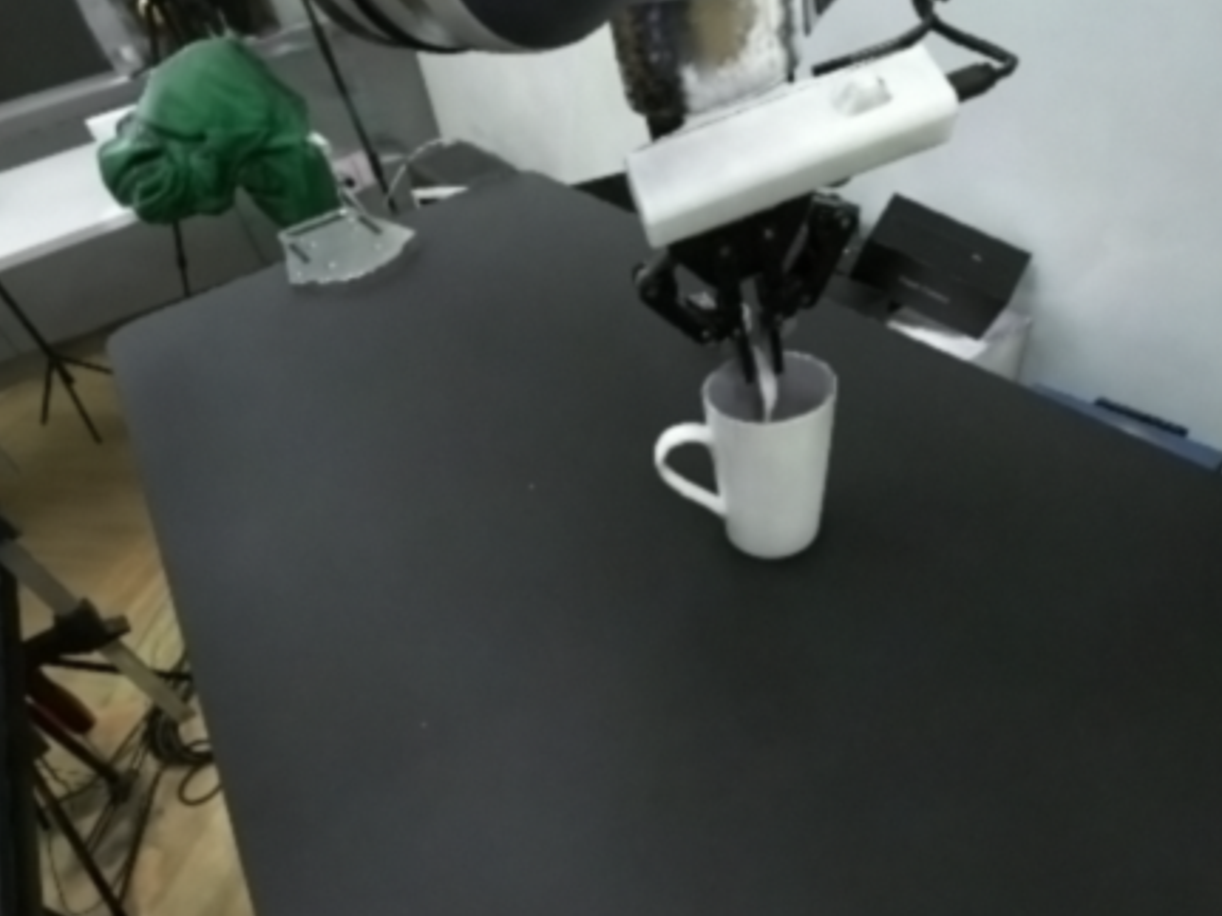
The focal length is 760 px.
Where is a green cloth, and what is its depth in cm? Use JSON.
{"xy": [250, 143], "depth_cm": 160.0}
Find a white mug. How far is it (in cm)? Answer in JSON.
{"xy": [778, 472], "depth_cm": 49.6}
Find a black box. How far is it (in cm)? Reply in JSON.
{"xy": [954, 259], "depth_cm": 101.3}
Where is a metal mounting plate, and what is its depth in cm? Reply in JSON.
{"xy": [375, 253], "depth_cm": 106.0}
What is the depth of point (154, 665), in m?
1.66
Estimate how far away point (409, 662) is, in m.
0.55
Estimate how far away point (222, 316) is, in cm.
104.9
